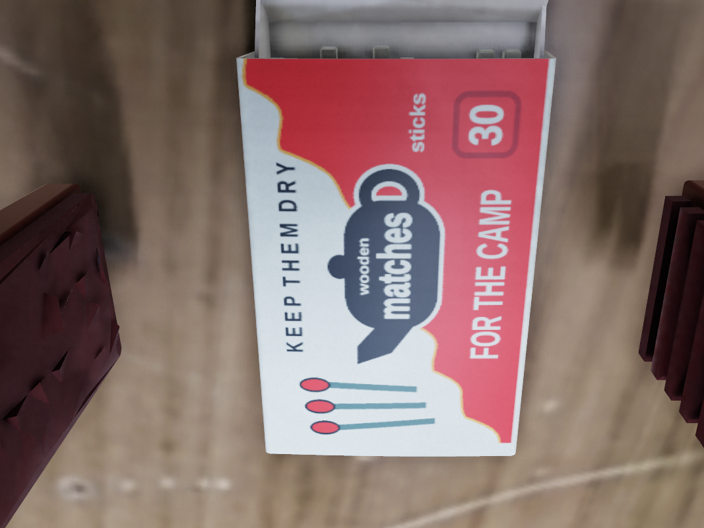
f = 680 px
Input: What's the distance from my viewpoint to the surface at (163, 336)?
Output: Roughly 4.0 in.
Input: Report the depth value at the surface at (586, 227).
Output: Close to 3.7 in.
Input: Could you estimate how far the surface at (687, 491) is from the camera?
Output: 4.4 in, roughly.
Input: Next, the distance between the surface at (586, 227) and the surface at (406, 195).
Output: roughly 1.2 in
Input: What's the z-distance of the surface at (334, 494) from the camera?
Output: Depth: 4.5 in.
